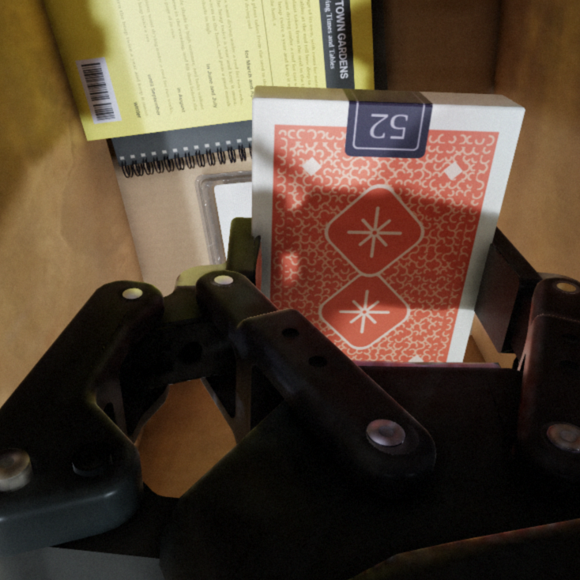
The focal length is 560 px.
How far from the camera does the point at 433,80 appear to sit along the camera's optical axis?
0.43 m

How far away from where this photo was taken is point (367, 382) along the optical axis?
3.36 inches

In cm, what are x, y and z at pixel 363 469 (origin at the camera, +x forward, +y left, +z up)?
(7.2, -0.9, -2.3)

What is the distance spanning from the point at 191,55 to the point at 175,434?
0.30 metres

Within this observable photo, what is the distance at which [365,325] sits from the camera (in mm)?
163

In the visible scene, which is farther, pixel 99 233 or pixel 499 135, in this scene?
pixel 99 233

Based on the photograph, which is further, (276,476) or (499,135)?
(499,135)

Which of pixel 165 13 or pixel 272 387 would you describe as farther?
pixel 165 13

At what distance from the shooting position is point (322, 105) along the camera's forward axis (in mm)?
131

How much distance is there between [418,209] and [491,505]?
0.09m

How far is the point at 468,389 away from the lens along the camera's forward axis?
96 mm

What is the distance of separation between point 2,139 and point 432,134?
0.24 metres

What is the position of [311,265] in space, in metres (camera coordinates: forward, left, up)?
(0.152, -0.006, 0.007)

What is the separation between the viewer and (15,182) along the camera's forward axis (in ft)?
0.97

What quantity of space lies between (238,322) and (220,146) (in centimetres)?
35.2

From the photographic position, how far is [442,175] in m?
0.14

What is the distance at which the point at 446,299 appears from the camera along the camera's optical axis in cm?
16.0
